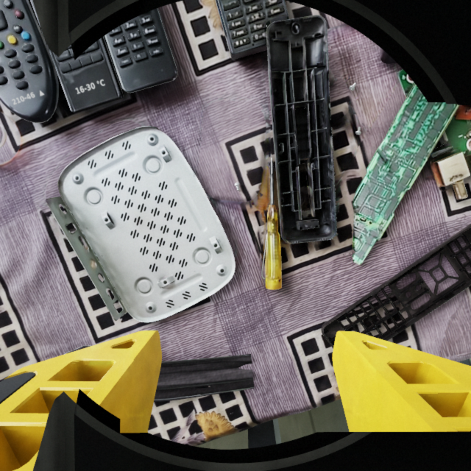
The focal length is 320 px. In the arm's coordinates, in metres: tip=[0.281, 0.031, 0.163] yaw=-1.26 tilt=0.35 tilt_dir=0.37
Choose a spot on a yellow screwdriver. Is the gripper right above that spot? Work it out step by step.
Yellow screwdriver: at (273, 277)
Where the gripper would land: (243, 246)
Offset right in the picture: about 0.027 m
Offset up in the picture: about -0.026 m
Picture right, in the arm's axes = (cos(yaw), sin(yaw)) = (cos(-1.26), sin(-1.26)) = (0.306, -0.952)
Picture up, in the arm's axes = (-sin(yaw), cos(yaw)) = (0.952, 0.306)
Move = offset right * picture right + offset up * picture up = 0.027 * (0.306, -0.952) + (-0.026) * (0.952, 0.306) = (-0.016, -0.034) m
Target = tip + move = (0.281, 0.031) + (-0.016, -0.034) = (0.265, -0.003) m
Length of the move = sqrt((-0.016)^2 + (-0.034)^2) = 0.038 m
Lined up (within 0.02 m)? 0.038 >= 0.02, so no
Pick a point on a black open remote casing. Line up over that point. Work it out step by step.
Black open remote casing: at (296, 134)
Where the gripper would land: (243, 246)
Offset right in the picture: about 0.046 m
Offset up in the picture: about 0.102 m
Picture right, in the arm's axes = (cos(yaw), sin(yaw)) = (cos(-1.26), sin(-1.26)) = (0.306, -0.952)
Picture up, in the arm's axes = (-sin(yaw), cos(yaw)) = (0.952, 0.306)
Move = offset right * picture right + offset up * picture up = 0.046 * (0.306, -0.952) + 0.102 * (0.952, 0.306) = (0.111, -0.013) m
Target = tip + move = (0.281, 0.031) + (0.111, -0.013) = (0.392, 0.018) m
Length of the move = sqrt(0.111^2 + (-0.013)^2) = 0.112 m
Lined up before moving (within 0.02 m)? 0.112 >= 0.02, so no
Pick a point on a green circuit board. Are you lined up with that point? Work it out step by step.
Green circuit board: at (419, 132)
Where the gripper would land: (243, 246)
Offset right in the picture: about 0.156 m
Offset up in the picture: about 0.104 m
Picture right, in the arm's axes = (cos(yaw), sin(yaw)) = (cos(-1.26), sin(-1.26)) = (0.306, -0.952)
Picture up, in the arm's axes = (-sin(yaw), cos(yaw)) = (0.952, 0.306)
Move = offset right * picture right + offset up * picture up = 0.156 * (0.306, -0.952) + 0.104 * (0.952, 0.306) = (0.147, -0.117) m
Target = tip + move = (0.281, 0.031) + (0.147, -0.117) = (0.428, -0.086) m
Length of the move = sqrt(0.147^2 + (-0.117)^2) = 0.188 m
Lined up (within 0.02 m)? 0.188 >= 0.02, so no
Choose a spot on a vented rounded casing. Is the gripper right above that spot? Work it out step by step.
Vented rounded casing: at (144, 199)
Where the gripper would land: (243, 246)
Offset right in the picture: about -0.094 m
Offset up in the picture: about 0.045 m
Picture right, in the arm's axes = (cos(yaw), sin(yaw)) = (cos(-1.26), sin(-1.26)) = (0.306, -0.952)
Picture up, in the arm's axes = (-sin(yaw), cos(yaw)) = (0.952, 0.306)
Move = offset right * picture right + offset up * picture up = -0.094 * (0.306, -0.952) + 0.045 * (0.952, 0.306) = (0.014, 0.103) m
Target = tip + move = (0.281, 0.031) + (0.014, 0.103) = (0.295, 0.134) m
Length of the move = sqrt(0.014^2 + 0.103^2) = 0.104 m
Lined up (within 0.02 m)? 0.104 >= 0.02, so no
